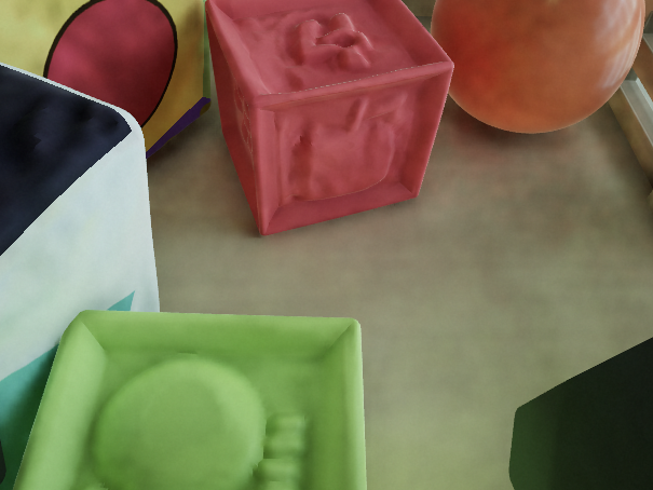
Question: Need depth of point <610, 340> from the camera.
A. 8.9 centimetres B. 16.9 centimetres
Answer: B

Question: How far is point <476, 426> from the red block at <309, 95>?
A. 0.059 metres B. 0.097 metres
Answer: B

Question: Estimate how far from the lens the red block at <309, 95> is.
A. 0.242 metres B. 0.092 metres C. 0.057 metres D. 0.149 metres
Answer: D

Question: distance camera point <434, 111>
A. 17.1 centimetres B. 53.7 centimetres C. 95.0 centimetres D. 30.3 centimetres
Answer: A

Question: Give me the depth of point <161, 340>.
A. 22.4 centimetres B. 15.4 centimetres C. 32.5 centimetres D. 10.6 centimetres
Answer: D

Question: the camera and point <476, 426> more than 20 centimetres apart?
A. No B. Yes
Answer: A

